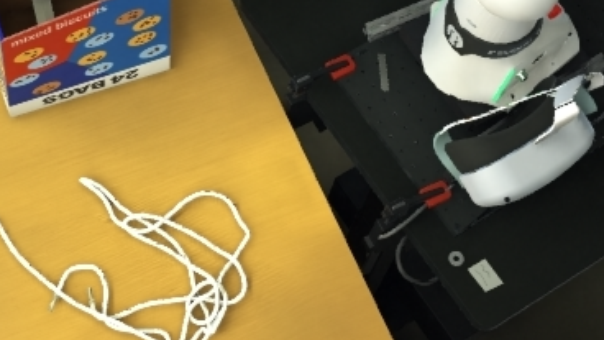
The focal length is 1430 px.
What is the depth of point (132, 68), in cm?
199.1
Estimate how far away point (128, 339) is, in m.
1.874
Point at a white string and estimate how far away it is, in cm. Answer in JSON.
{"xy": [120, 327], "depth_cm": 186.6}
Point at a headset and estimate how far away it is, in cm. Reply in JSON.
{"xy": [549, 150], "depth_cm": 185.9}
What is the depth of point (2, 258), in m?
1.908
